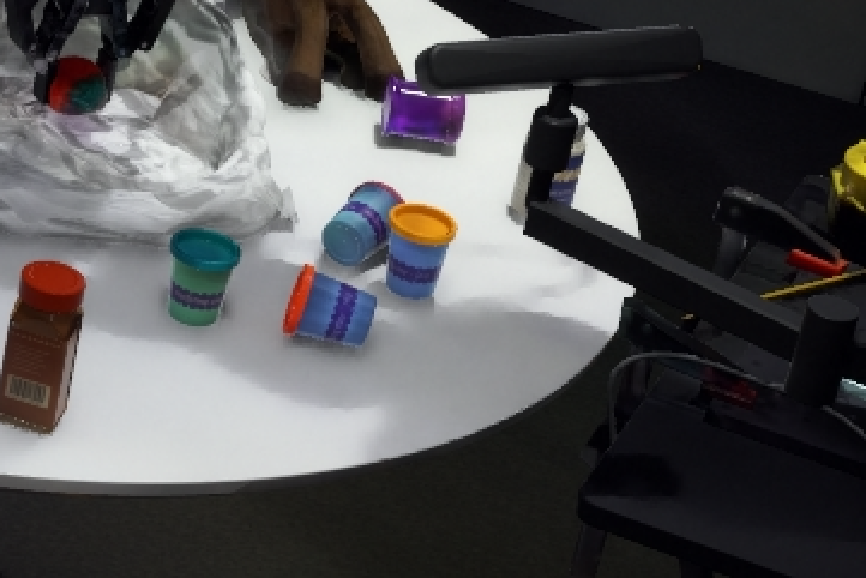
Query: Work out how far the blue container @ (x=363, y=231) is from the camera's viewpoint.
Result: Looking through the camera, the blue container @ (x=363, y=231) is about 10.0 ft away.
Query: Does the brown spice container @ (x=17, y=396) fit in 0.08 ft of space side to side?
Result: nope
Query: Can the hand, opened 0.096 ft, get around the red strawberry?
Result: nope
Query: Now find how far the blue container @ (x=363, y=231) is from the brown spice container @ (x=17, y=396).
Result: A straight line from the brown spice container @ (x=17, y=396) to the blue container @ (x=363, y=231) would be 1.2 ft long.
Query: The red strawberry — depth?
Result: The distance between the lens and the red strawberry is 10.3 ft.
